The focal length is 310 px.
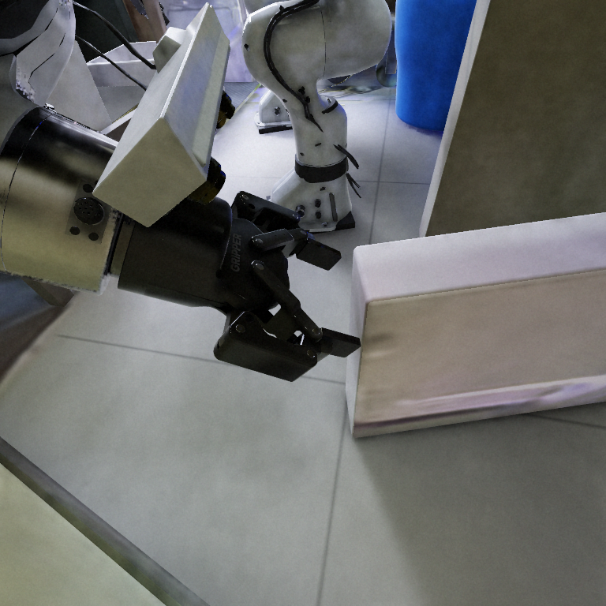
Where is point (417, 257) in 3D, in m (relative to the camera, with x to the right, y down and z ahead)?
(0.091, -0.036, 0.247)

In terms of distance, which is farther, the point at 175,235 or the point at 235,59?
the point at 235,59

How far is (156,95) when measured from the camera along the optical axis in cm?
11.6

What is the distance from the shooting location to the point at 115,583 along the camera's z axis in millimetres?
297

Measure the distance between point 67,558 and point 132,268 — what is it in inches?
12.26

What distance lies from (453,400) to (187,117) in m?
0.40

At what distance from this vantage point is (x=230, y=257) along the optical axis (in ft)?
0.67

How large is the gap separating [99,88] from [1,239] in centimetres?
121.7

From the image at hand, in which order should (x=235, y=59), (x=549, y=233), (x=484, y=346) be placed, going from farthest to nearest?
(x=235, y=59)
(x=484, y=346)
(x=549, y=233)

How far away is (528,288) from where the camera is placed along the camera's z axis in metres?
0.22

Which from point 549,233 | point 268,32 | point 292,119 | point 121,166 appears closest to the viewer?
point 121,166

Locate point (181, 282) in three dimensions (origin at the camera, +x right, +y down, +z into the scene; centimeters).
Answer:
(-6.9, -1.2, 17.7)

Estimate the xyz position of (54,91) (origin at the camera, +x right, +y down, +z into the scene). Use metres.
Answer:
(-0.513, -0.437, 0.643)

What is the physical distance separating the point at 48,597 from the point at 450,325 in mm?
360

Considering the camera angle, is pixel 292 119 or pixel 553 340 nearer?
pixel 553 340

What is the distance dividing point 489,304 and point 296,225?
0.17m

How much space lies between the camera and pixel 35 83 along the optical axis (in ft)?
0.55

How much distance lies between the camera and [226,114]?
16.4cm

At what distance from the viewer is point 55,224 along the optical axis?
139 millimetres

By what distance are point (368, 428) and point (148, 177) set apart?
1.337 ft

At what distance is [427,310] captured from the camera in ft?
0.77

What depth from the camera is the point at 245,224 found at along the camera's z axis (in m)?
0.23

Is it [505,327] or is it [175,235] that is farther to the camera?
[505,327]
